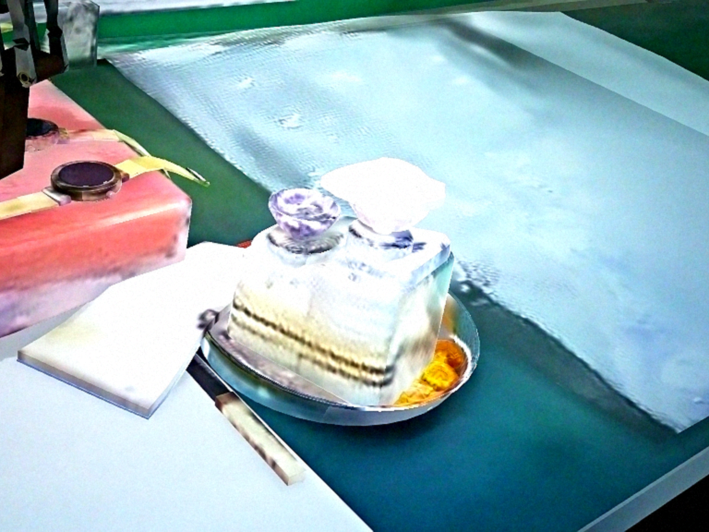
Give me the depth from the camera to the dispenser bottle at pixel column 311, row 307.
55 cm.
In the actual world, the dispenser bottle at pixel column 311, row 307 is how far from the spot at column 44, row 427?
15 cm.
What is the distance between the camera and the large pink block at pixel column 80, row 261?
56 cm.
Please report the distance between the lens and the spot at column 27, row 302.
55 cm.
